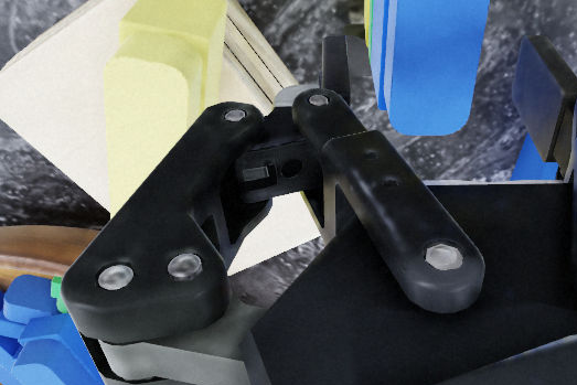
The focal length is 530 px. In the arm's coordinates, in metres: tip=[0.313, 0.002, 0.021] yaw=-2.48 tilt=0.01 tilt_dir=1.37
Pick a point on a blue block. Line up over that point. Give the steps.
Blue block: at (429, 83)
Spot straight below the gripper: (427, 51)
Error right in the picture ≈ 0.002 m
Error up in the picture ≈ -0.013 m
Picture right, in the arm's axes = (cos(yaw), sin(yaw)) = (cos(-2.48), sin(-2.48)) = (-0.789, -0.614)
Picture up, in the arm's axes = (-sin(yaw), cos(yaw)) = (0.614, -0.789)
Move = error right · picture right + error up · picture up = 0.002 · (-0.789, -0.614) + (-0.013) · (0.614, -0.789) = (-0.010, 0.009) m
Target = tip + move = (0.313, 0.002) + (-0.010, 0.009) = (0.303, 0.011) m
Length of the move = √((-0.010)² + 0.009²) = 0.013 m
Lined up before moving (within 0.02 m)? 0.013 < 0.02, so yes
